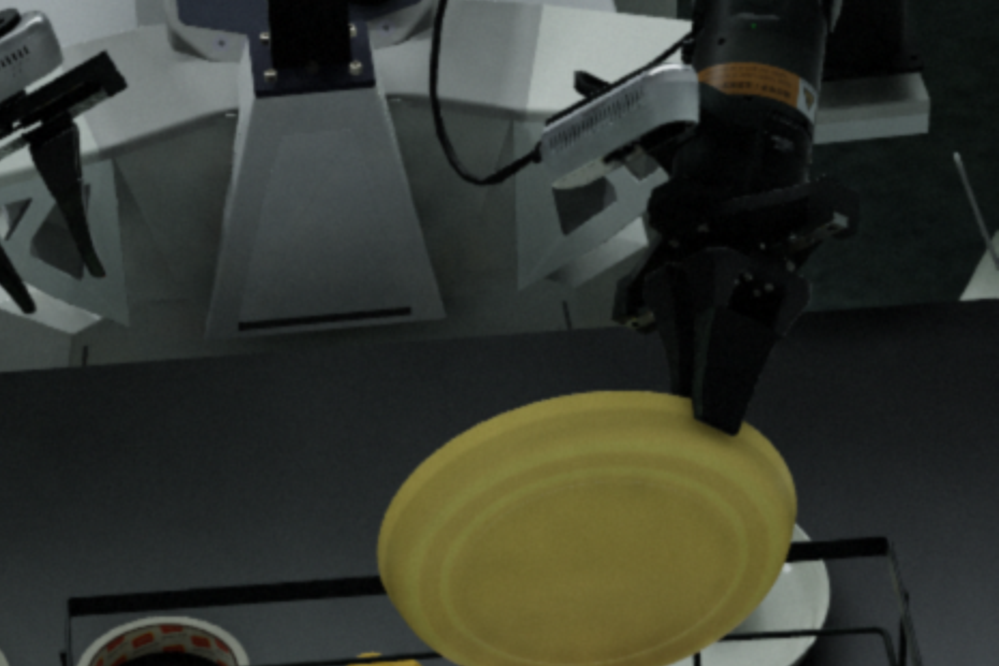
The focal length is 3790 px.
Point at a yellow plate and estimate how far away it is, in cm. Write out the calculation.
Location: (512, 546)
Edge pixels: (378, 538), (792, 538)
Size in pixels = 792 - 378 = 414 px
Real size ~ 17.9 cm
Depth = focal length * real size / size in pixels = 3790 * 17.9 / 414 = 163.9 cm
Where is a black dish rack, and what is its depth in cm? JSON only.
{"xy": [267, 596], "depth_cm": 183.1}
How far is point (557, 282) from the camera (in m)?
2.401
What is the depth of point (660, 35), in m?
2.270
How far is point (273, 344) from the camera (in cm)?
242.0
